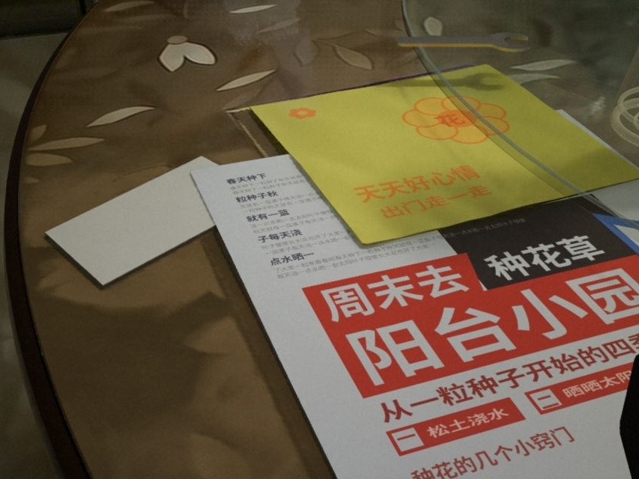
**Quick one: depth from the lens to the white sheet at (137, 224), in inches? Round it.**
Depth: 15 inches.

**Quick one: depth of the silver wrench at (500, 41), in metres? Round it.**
It's 0.50 metres away.

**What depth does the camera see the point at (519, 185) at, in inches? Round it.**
The camera is 16 inches from the point at (519, 185).

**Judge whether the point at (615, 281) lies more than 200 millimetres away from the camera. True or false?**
true

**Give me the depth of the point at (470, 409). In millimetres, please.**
The point at (470, 409) sits about 297 millimetres away.

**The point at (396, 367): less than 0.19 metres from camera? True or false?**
false

